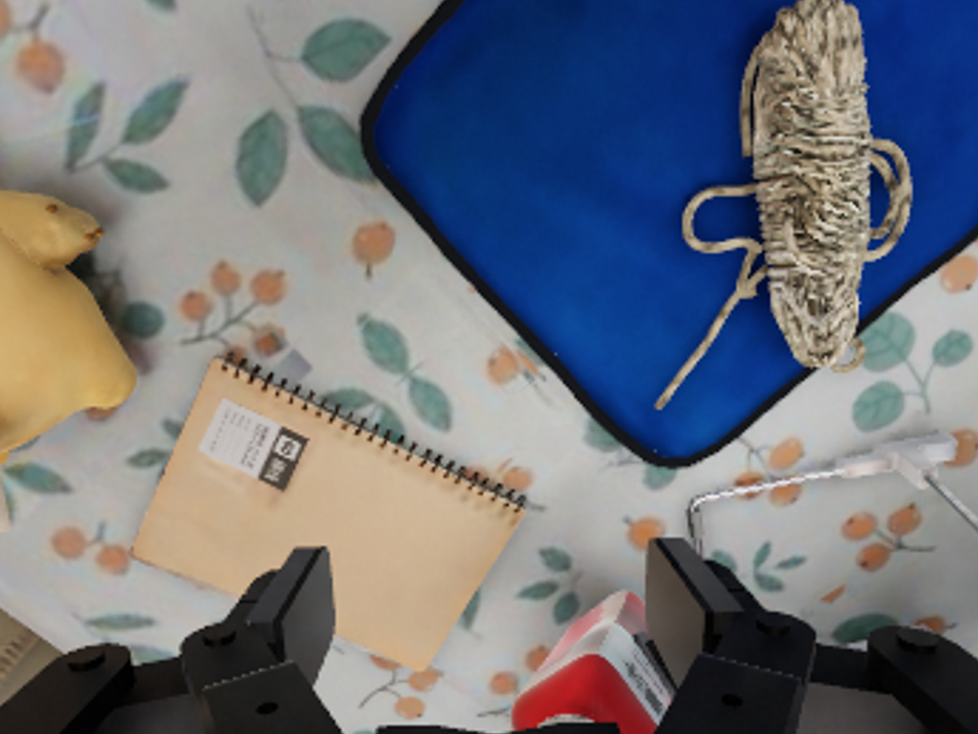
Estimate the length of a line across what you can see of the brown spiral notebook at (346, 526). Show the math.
Actual size: about 20.6 cm
Edge pixels: (174, 452), (480, 584)
Size in pixels = sqrt((480 - 174)^2 + (584 - 452)^2) = 333 px
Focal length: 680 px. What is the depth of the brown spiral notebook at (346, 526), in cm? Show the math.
Distance = focal length * actual size / size in pixels = 680 * 20.6 / 333 = 42.1 cm
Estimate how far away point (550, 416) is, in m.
0.413
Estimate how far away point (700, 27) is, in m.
0.335
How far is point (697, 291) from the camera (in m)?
0.383
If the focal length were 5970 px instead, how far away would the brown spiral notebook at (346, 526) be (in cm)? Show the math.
Distance = focal length * actual size / size in pixels = 5970 * 20.6 / 333 = 369.3 cm
